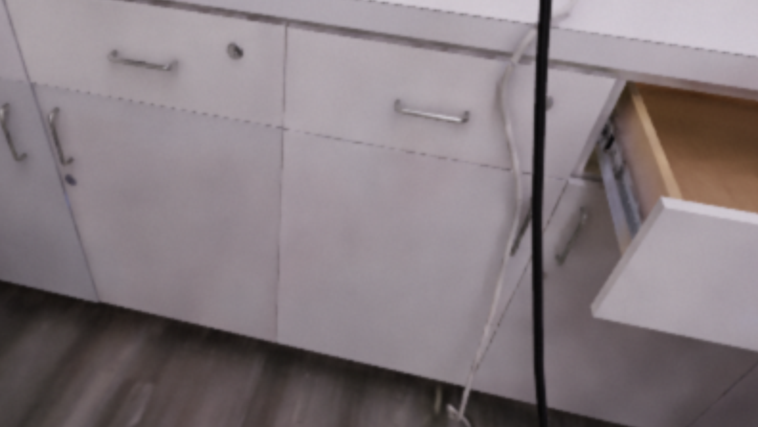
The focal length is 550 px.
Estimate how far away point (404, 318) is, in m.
1.118
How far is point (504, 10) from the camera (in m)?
0.720
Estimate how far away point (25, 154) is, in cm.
104.8
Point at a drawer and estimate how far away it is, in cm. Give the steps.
Position in the image: (81, 31)
Edges: (15, 32), (284, 74)
Apparent span = sqrt((284 - 15)^2 + (74 - 32)^2) = 272 px
Actual span: about 44.8 cm
Depth = focal length * actual span / apparent span = 550 * 44.8 / 272 = 90.6 cm
